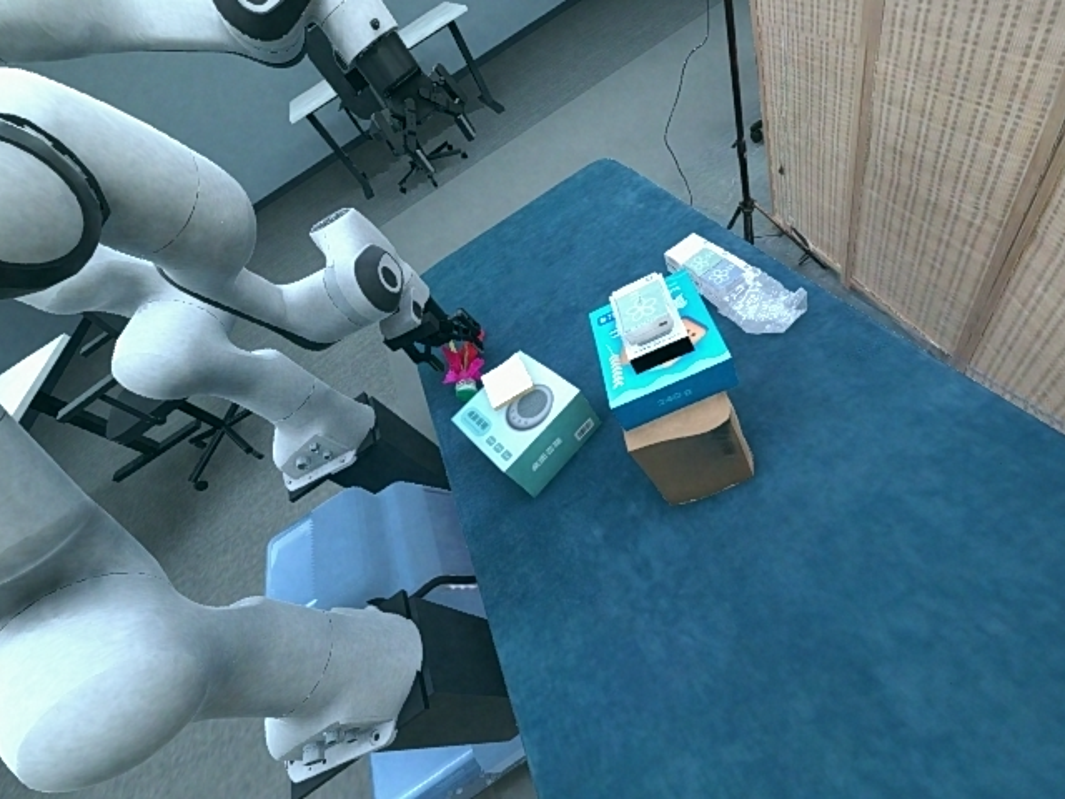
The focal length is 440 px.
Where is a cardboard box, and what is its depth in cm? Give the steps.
Position in the image: (721, 458)
Opposite edges: (644, 470), (742, 434)
Apparent size = sqrt((742 - 644)^2 + (470 - 434)^2) = 104 px
Actual size ≈ 12.1 cm
Depth = focal length * actual size / apparent size = 440 * 12.1 / 104 = 51.2 cm
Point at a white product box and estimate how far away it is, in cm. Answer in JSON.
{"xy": [656, 350], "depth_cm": 46.4}
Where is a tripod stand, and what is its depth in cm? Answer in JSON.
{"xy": [746, 205], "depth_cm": 140.4}
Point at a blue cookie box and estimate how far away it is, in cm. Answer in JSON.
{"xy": [703, 372], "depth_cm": 45.8}
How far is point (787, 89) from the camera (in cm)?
138.3
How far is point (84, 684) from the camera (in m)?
0.29
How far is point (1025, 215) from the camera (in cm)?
87.2
